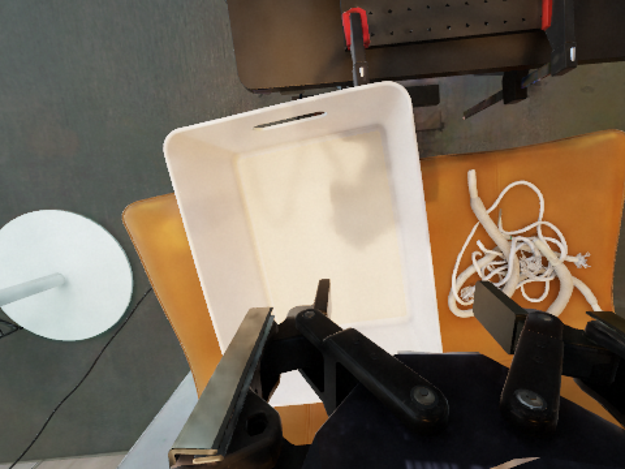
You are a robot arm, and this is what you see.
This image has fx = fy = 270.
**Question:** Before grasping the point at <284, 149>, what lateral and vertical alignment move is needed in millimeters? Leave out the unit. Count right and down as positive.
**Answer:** (-143, -102)

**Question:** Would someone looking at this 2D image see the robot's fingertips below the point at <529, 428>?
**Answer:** no

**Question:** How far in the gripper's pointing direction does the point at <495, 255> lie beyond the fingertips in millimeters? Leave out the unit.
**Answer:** 339

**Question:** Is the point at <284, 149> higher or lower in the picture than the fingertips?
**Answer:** higher

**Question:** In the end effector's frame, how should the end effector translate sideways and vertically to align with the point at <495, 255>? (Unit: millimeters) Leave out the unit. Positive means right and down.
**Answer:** (250, 93)

